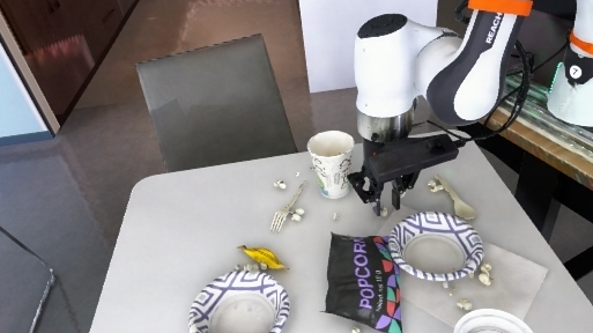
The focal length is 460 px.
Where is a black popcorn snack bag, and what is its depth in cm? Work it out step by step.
Position in the image: (373, 288)
Edges: (327, 276), (399, 287)
Span in pixels = √((399 − 327)² + (287 − 276)²) = 73 px
Real span ≈ 11.3 cm
Depth = focal length × real span / span in pixels = 460 × 11.3 / 73 = 71.2 cm
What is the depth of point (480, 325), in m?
0.558
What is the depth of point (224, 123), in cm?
148.1
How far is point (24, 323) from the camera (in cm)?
164.4
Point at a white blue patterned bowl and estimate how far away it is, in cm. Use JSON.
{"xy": [219, 323], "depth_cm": 71.2}
